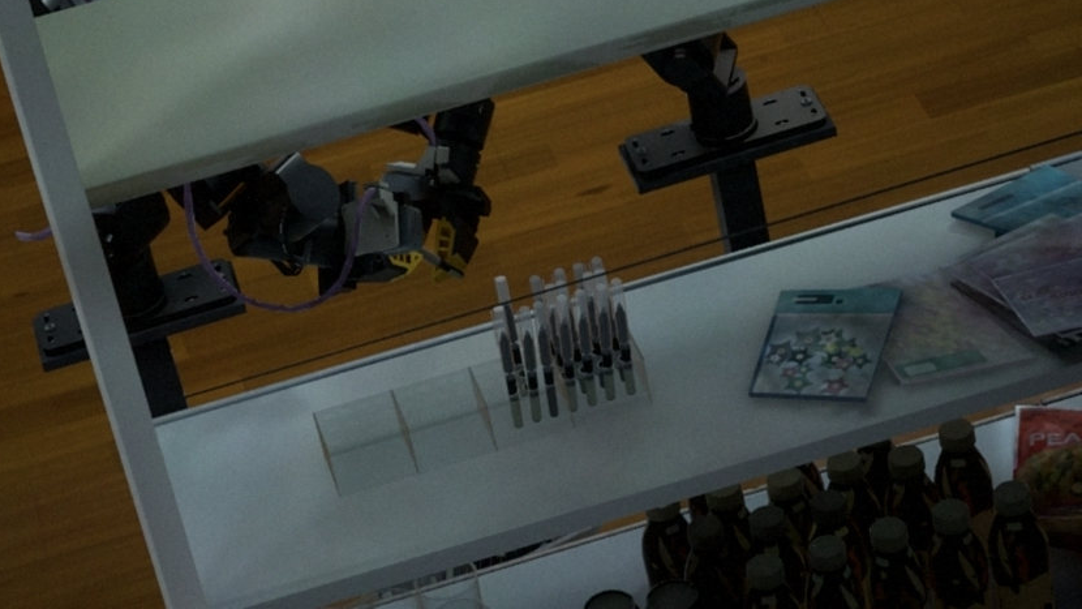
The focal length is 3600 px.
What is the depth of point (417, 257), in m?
3.501
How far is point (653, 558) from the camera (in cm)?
353.7
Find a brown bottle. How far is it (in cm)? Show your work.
Pixel: (954, 549)
Edges: (926, 559), (985, 551)
Apparent size = √((985 − 926)² + (559 − 551)²) = 60 px
True size ≈ 5.6 cm
Depth = focal length × true size / apparent size = 3600 × 5.6 / 60 = 336.0 cm
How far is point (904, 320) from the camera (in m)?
3.382
